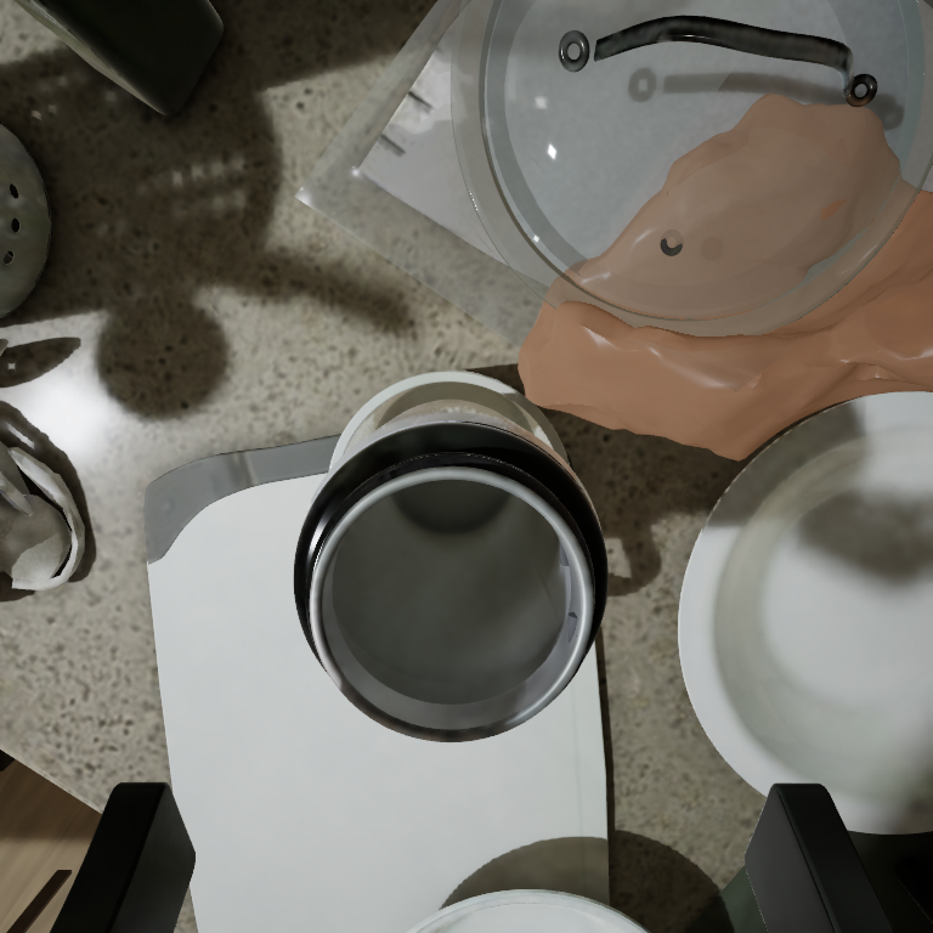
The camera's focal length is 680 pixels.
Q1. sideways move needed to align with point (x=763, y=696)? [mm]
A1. 157 millimeters right

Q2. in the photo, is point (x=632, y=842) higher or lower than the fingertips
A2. Lower

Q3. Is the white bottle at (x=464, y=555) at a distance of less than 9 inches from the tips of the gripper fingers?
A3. Yes

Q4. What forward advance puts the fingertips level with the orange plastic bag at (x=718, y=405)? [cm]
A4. 17.2 centimeters

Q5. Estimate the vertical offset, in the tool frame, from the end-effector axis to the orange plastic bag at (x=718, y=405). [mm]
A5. 22 millimeters down

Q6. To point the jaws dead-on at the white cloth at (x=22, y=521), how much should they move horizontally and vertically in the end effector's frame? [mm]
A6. 229 millimeters left and 110 millimeters down

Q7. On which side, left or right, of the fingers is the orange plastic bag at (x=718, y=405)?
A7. Right

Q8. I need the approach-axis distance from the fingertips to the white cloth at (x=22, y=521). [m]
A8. 0.213 meters

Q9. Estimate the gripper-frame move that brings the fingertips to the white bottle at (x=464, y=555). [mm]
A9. 1 millimeter left, 85 millimeters down and 156 millimeters forward

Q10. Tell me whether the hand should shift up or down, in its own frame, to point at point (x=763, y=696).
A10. Down

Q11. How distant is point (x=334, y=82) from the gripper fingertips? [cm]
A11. 33.6 centimeters

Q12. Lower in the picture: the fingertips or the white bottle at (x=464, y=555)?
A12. The fingertips

